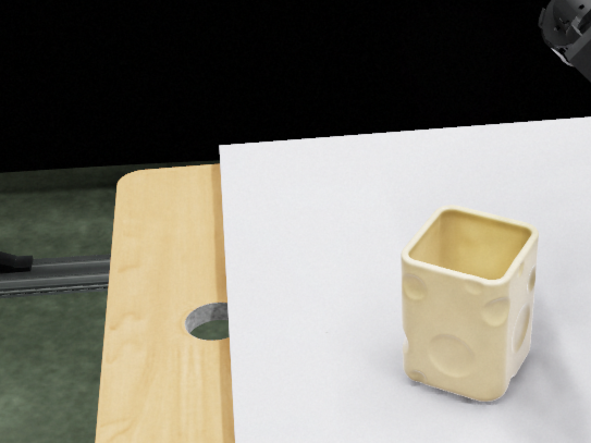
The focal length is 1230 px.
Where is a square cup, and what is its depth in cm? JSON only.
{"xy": [445, 334], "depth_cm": 85.3}
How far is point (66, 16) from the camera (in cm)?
204.2
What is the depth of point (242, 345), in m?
0.927
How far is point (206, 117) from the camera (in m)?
2.157
